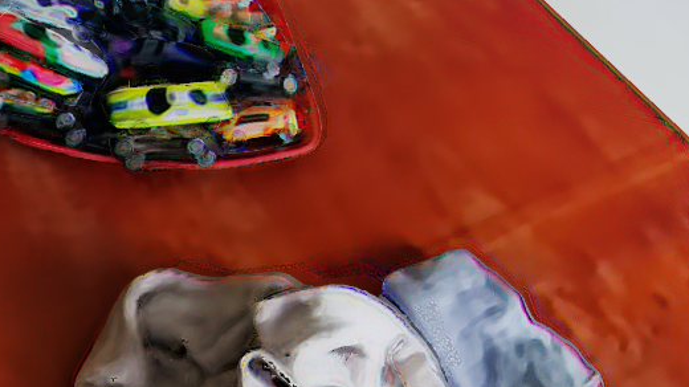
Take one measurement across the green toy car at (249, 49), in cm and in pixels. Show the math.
True size ~ 6.1 cm
Edges: (193, 32), (284, 60)
Size in pixels = sqrt((284 - 193)**2 + (60 - 32)**2) = 95 px
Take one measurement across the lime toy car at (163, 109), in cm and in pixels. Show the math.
True size ~ 7.4 cm
Edges: (107, 117), (236, 99)
Size in pixels = sqrt((236 - 107)**2 + (117 - 99)**2) = 130 px
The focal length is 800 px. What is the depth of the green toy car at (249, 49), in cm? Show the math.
Depth = focal length * true size / size in pixels = 800 * 6.1 / 95 = 51.4 cm
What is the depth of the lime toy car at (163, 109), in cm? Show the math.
Depth = focal length * true size / size in pixels = 800 * 7.4 / 130 = 45.5 cm
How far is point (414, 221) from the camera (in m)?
0.53
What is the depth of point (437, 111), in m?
0.62
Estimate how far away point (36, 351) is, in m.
0.39
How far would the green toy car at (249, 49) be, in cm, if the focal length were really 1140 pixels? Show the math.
Depth = focal length * true size / size in pixels = 1140 * 6.1 / 95 = 73.2 cm
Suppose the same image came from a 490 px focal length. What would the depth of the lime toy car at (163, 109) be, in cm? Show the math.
Depth = focal length * true size / size in pixels = 490 * 7.4 / 130 = 27.9 cm
